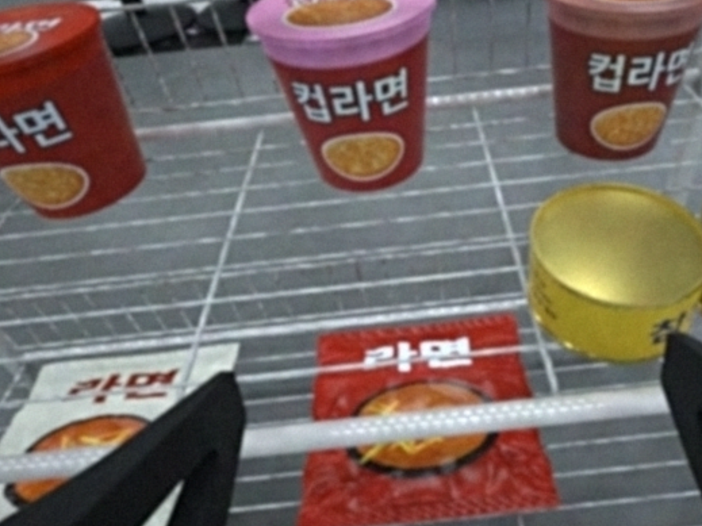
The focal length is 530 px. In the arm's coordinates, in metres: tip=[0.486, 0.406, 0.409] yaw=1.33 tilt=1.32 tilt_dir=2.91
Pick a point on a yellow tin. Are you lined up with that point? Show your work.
Yellow tin: pixel (587, 298)
Going straight down, the gripper lands: below the picture
Error right in the picture ≈ 0.055 m
Error up in the picture ≈ 0.069 m
Picture right, in the arm's axes = (cos(yaw), sin(yaw)) = (cos(1.33), sin(1.33)) = (0.238, 0.971)
Picture up, in the arm's axes = (-sin(yaw), cos(yaw)) = (-0.971, 0.238)
Move = error right × picture right + error up × picture up = 0.055 × (0.238, 0.971) + 0.069 × (-0.971, 0.238) = (-0.054, 0.070) m
Goal = tip + move = (0.486, 0.406) + (-0.054, 0.070) = (0.432, 0.476) m
Distance to move = √((-0.054)² + 0.070²) = 0.088 m
Lined up (within 0.02 m)? 0.088 ≥ 0.02, so no
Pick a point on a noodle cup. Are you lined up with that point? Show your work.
Noodle cup: pixel (603, 107)
Going straight down, the gripper lands: below the picture
Error right in the picture ≈ 0.100 m
Error up in the picture ≈ 0.204 m
Picture right, in the arm's axes = (cos(yaw), sin(yaw)) = (cos(1.33), sin(1.33)) = (0.238, 0.971)
Picture up, in the arm's axes = (-sin(yaw), cos(yaw)) = (-0.971, 0.238)
Move = error right × picture right + error up × picture up = 0.100 × (0.238, 0.971) + 0.204 × (-0.971, 0.238) = (-0.174, 0.146) m
Goal = tip + move = (0.486, 0.406) + (-0.174, 0.146) = (0.312, 0.552) m
Distance to move = √((-0.174)² + 0.146²) = 0.227 m
Lined up (within 0.02 m)? 0.227 ≥ 0.02, so no
